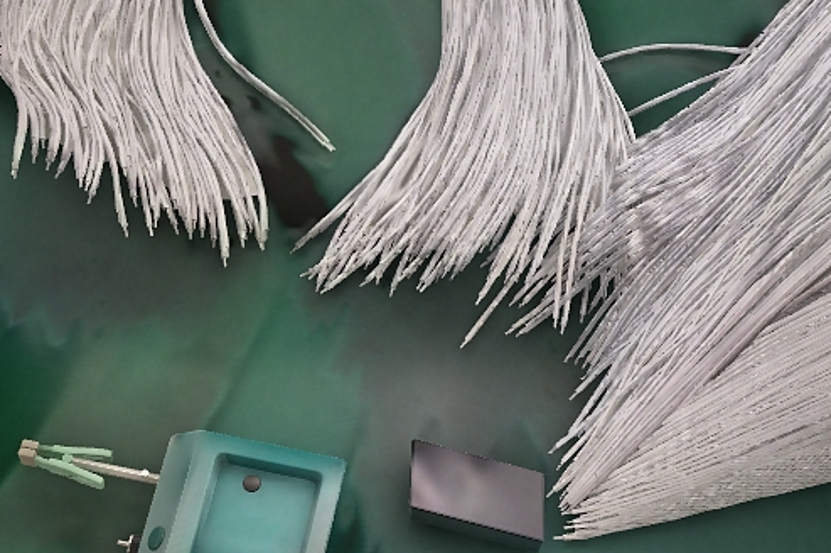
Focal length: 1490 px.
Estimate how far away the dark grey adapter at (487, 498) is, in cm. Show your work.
Actual span ≈ 9.0 cm
Edge pixels: (409, 478), (544, 514)
Apparent span = √((544 - 409)² + (514 - 478)²) = 140 px
Distance from the camera = focal length × actual span / apparent span = 1490 × 9.0 / 140 = 95.8 cm
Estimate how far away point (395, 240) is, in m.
1.04
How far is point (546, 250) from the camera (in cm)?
107.3
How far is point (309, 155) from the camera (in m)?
1.06
